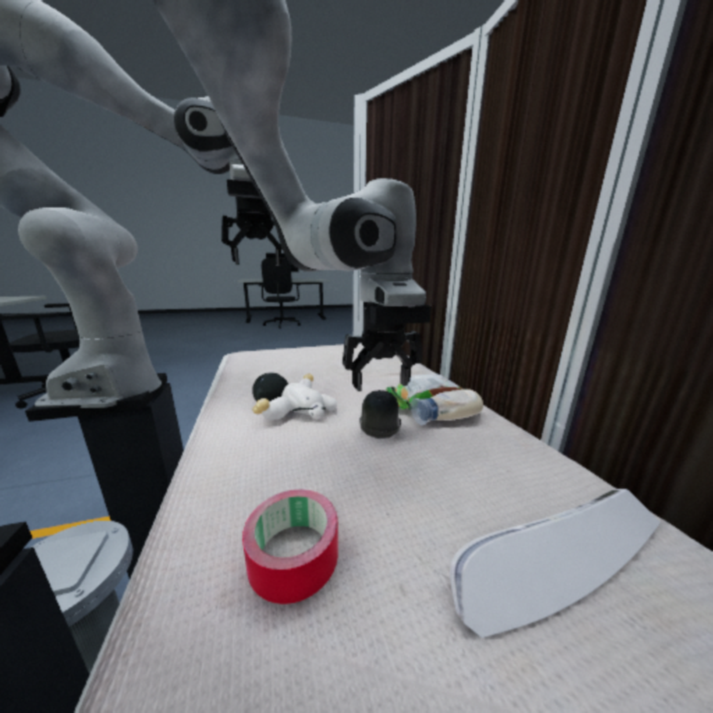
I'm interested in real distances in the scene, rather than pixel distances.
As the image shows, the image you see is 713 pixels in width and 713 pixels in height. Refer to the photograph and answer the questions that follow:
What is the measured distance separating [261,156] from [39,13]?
0.48 metres

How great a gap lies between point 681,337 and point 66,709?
1.08 meters

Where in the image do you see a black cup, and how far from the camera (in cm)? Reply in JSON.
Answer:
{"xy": [375, 404], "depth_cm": 53.1}

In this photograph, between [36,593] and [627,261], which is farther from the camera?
[627,261]

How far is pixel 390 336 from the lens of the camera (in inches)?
20.11

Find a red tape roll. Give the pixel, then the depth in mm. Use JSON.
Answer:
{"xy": [281, 573], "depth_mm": 265}

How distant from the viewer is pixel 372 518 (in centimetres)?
37.2

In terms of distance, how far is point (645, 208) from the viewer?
1.813 ft

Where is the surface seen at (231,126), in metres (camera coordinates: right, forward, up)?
(-0.144, 0.334, 0.267)

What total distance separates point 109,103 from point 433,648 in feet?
3.21

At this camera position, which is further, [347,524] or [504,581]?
[347,524]

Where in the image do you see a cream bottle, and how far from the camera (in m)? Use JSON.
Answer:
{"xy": [467, 404], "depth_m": 0.589}

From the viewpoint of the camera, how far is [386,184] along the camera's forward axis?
1.345ft

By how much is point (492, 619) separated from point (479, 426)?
36.3cm

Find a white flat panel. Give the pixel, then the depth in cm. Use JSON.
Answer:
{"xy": [553, 552], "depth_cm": 30.5}

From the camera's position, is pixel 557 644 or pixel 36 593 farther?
pixel 36 593

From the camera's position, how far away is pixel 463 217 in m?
1.07

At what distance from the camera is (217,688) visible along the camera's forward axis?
0.729ft

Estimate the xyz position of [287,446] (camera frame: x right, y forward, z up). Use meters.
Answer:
(-0.123, 0.518, -0.161)

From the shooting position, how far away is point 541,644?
0.25 m

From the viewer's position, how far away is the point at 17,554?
323 millimetres
